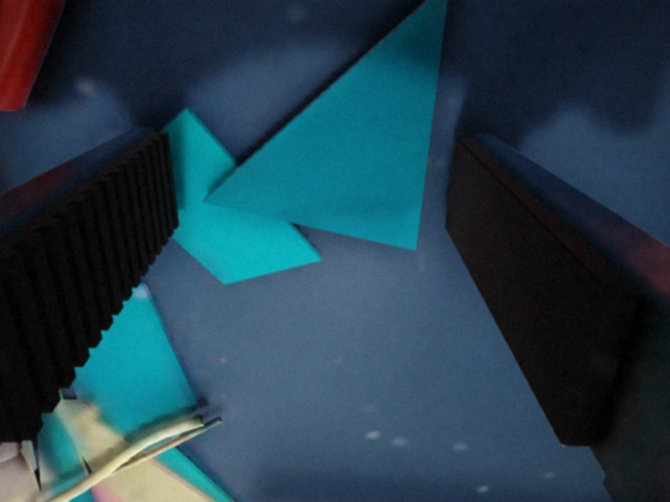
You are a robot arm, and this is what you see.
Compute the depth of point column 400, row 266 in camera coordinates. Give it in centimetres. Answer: 12 cm, roughly.
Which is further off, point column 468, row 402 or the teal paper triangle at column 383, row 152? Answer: Point column 468, row 402 is the more distant one.
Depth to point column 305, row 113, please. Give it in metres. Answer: Approximately 0.10 m.
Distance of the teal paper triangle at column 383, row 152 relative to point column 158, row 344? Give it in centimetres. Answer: It comes to 8 cm.
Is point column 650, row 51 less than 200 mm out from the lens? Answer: yes
